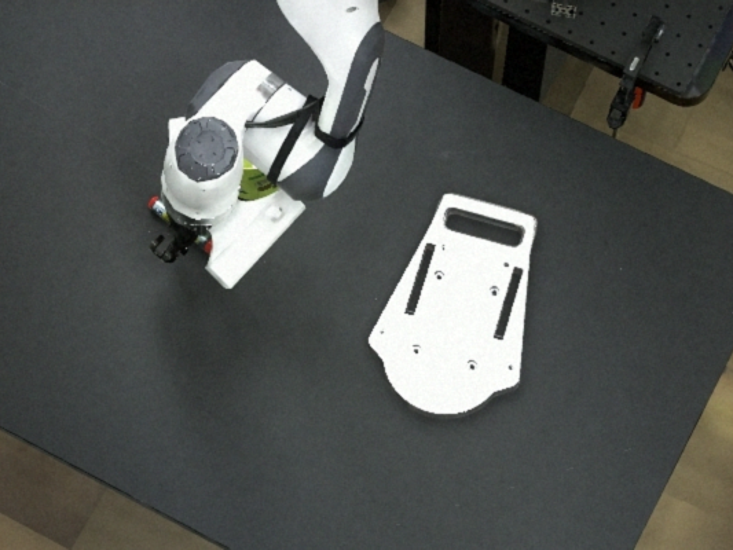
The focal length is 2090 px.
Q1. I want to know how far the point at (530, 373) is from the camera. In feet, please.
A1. 8.3 feet

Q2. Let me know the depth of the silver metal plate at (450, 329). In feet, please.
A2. 8.3 feet

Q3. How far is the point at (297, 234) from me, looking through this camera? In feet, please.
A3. 8.6 feet

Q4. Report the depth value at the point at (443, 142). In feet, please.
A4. 8.7 feet

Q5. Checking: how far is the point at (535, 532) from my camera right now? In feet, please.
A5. 8.1 feet

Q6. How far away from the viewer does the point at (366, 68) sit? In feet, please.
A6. 7.2 feet

